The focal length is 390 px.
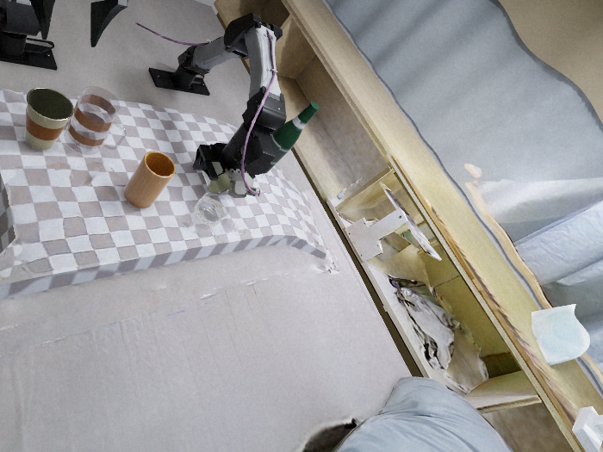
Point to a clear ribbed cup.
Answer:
(211,212)

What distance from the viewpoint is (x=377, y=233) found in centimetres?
129.3

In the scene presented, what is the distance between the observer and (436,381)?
1.16 m

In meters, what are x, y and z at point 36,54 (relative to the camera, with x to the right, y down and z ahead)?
(-0.669, -0.436, 0.894)

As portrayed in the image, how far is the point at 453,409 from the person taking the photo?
3.429 ft

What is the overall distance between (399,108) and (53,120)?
4.078 feet

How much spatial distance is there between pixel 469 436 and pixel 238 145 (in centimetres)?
87.0

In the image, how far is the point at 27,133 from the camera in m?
0.70

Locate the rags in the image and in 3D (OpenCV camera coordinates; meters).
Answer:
[438, 329], at (0.423, 0.325, 1.313)

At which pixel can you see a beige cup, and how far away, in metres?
(46, 130), 0.685 metres

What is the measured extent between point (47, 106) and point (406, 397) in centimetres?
110.3

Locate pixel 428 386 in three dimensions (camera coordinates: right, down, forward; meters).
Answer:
(0.333, 0.430, 1.111)

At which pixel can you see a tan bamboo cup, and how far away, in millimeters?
(152, 167), 816 millimeters

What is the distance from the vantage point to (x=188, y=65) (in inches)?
44.58

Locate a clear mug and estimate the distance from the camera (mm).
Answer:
(95, 117), 725 mm

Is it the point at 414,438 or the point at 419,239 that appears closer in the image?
the point at 414,438

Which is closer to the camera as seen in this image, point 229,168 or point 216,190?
point 229,168

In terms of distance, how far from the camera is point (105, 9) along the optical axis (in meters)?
0.66

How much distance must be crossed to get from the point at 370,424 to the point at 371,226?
584mm

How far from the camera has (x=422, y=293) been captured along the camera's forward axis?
1376 millimetres

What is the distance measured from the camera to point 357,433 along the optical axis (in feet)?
3.06

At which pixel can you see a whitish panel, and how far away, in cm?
(383,248), 136.6 cm

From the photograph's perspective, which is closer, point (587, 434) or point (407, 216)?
point (587, 434)
